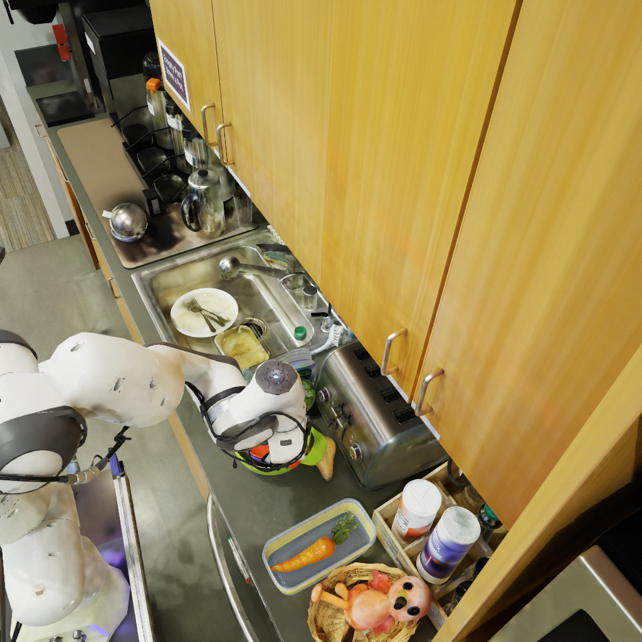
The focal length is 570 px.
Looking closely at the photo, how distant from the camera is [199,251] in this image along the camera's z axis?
1873 mm

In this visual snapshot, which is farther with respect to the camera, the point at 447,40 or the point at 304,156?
the point at 304,156

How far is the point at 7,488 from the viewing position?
61.5cm

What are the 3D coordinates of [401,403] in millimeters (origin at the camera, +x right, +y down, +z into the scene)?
(178, 182, 1259)

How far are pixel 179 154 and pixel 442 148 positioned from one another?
148.1 cm

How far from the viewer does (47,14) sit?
211.6 centimetres

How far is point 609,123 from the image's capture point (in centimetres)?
45.6

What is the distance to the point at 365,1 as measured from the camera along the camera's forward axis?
2.213ft

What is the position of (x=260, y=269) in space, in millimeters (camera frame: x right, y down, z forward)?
(-176, -148, 1658)

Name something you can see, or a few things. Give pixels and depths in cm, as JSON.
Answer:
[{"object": "silver metal pitcher", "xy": [205, 228], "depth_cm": 188.0}]

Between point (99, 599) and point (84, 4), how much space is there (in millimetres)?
2080

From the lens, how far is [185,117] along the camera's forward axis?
1.745m

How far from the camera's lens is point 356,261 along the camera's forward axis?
0.936 m

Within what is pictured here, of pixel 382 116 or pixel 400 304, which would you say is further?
pixel 400 304

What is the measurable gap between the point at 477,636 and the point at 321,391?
762 millimetres

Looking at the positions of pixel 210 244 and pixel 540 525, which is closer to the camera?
pixel 540 525

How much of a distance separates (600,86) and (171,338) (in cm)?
136.6

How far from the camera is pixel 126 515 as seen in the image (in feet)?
4.063
